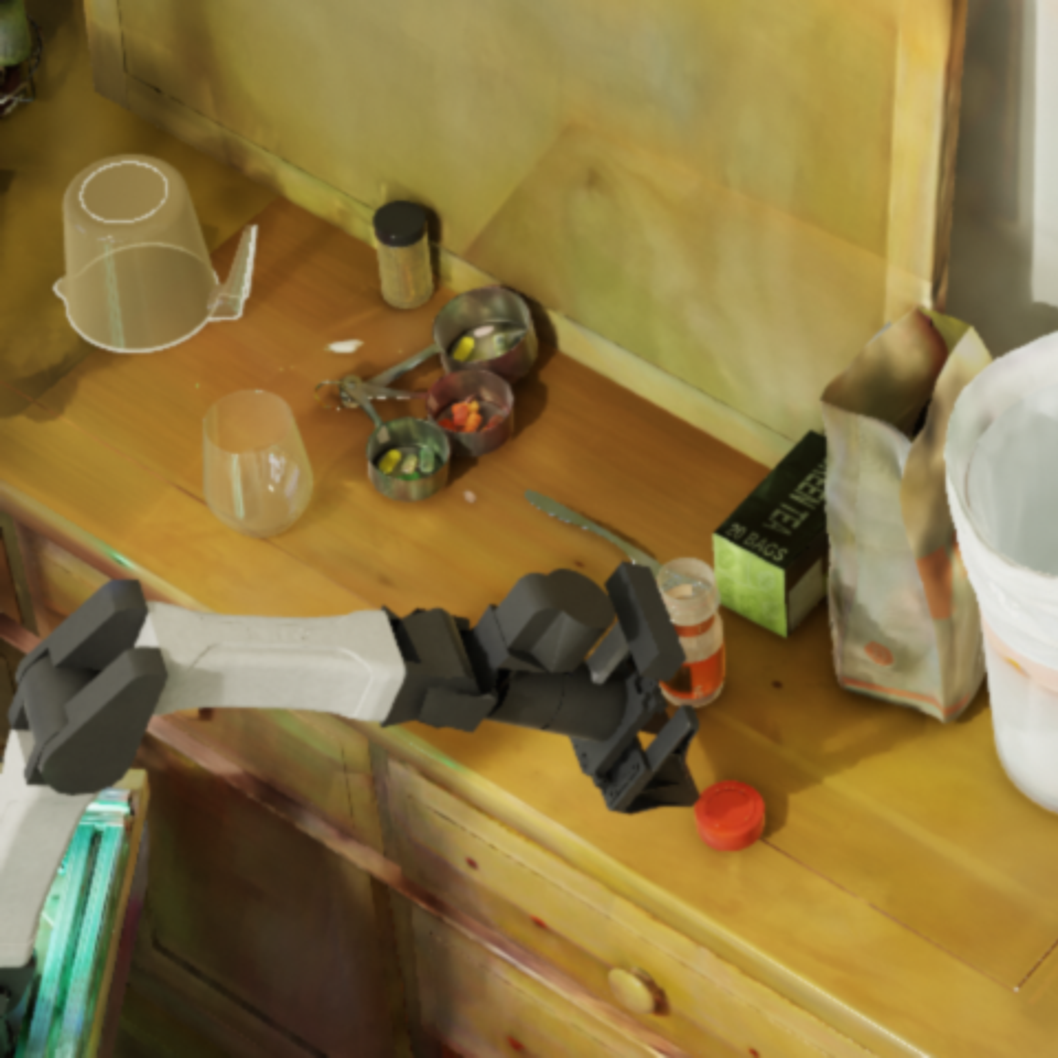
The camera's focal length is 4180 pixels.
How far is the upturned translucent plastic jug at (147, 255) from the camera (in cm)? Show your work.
Actual span ≈ 15.6 cm
Opposite edges: (64, 245), (253, 268)
Span in the image = √((253 − 64)² + (268 − 245)²) = 190 px
Distance = focal length × actual span / span in the image = 4180 × 15.6 / 190 = 343.2 cm
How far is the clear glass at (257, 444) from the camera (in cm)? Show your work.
Actual span ≈ 11.6 cm
Opposite edges: (257, 390), (257, 537)
Span in the image = 537 − 390 = 147 px
Distance = focal length × actual span / span in the image = 4180 × 11.6 / 147 = 329.9 cm
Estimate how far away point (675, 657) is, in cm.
295.1
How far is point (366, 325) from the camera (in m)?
3.51
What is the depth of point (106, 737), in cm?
282.5
